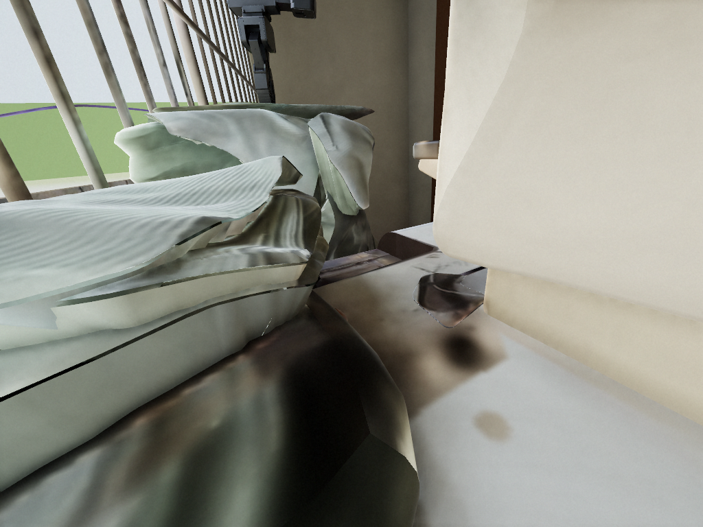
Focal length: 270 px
Input: how far away is the garment seen at 338,156 from the camera in this shot
Tell me briefly.
Output: From the viewpoint of this photo, the garment seen at 338,156 is 295 mm away.
Input: Looking at this photo, what's the depth of pixel 333,167? Tell me briefly.
Output: Relative to the camera, pixel 333,167 sits at a depth of 291 mm.
Input: Verify: pixel 364,190 has smaller depth from the camera than the fabric layers seen at 88,389.
Output: No.
Input: Please report the distance between the lens and the folded green fabric seen at 89,231. Tell me briefly.
Output: The folded green fabric seen at 89,231 is at a depth of 52 mm.
Input: Estimate how far from the lens pixel 432,111 is. Tell me briefly.
Output: The distance from the camera to pixel 432,111 is 1951 mm.
